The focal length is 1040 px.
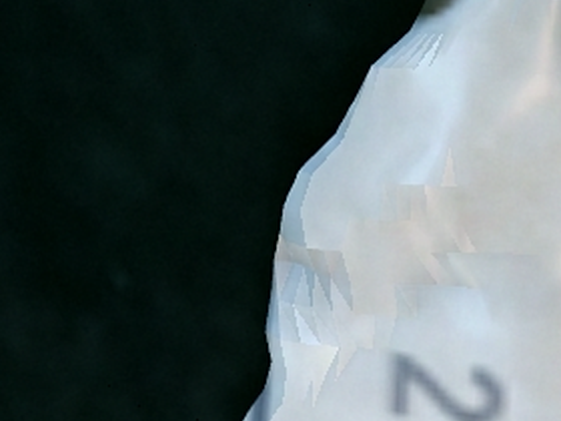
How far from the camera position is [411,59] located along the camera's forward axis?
0.142 m

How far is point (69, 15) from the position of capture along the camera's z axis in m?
0.161

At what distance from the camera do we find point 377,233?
142mm

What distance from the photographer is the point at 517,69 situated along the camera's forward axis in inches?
5.44

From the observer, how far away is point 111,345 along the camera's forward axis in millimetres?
169

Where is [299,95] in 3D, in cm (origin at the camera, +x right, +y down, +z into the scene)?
(0.3, -1.7, 15.8)

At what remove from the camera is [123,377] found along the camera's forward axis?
0.558ft

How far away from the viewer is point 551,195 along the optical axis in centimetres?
14.2

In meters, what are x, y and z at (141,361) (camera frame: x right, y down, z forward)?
(-0.022, 0.024, 0.169)

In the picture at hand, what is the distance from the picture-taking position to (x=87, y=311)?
6.65 inches

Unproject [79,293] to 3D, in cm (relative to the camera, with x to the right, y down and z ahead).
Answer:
(-3.2, 1.3, 16.9)

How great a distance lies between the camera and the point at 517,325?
14.2 cm
